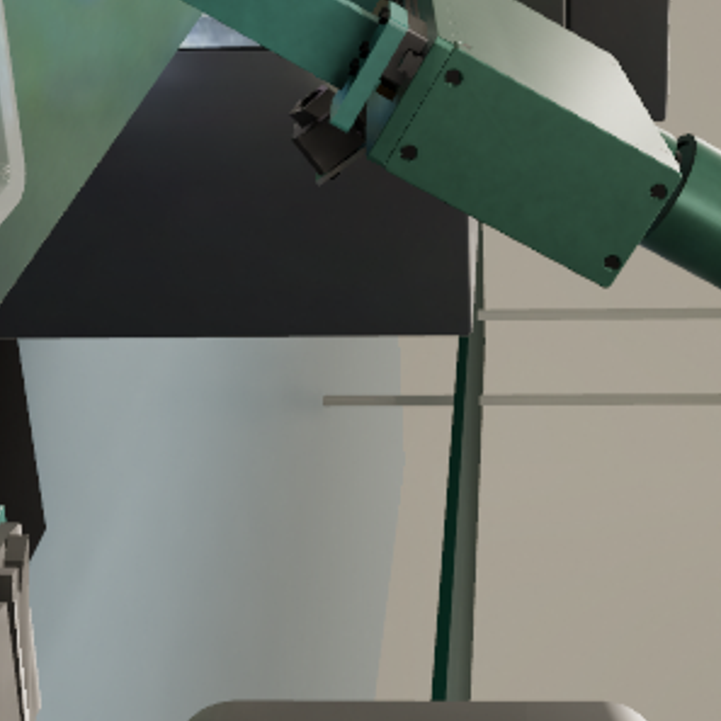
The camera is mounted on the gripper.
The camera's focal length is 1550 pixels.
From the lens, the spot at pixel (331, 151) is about 528mm away.
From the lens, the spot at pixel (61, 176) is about 743mm away.
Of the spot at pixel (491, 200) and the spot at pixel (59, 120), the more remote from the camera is the spot at pixel (59, 120).
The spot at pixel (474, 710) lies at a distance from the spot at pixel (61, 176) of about 692mm.
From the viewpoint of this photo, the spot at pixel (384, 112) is 470mm away.
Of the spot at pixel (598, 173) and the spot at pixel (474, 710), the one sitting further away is the spot at pixel (598, 173).
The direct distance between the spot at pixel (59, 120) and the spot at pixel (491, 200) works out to 334mm.
